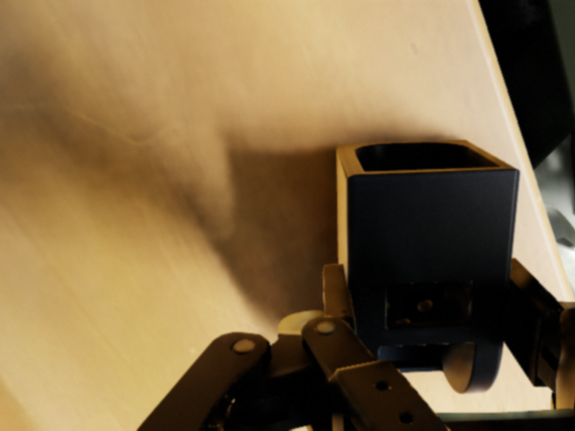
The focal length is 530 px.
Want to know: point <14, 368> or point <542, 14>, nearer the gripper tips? Point <14, 368>
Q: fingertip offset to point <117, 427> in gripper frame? Left: 11.0 cm, down: 7.2 cm and forward: 2.3 cm
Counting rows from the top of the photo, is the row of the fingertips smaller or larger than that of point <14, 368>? Smaller
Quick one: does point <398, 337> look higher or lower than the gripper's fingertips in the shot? Lower
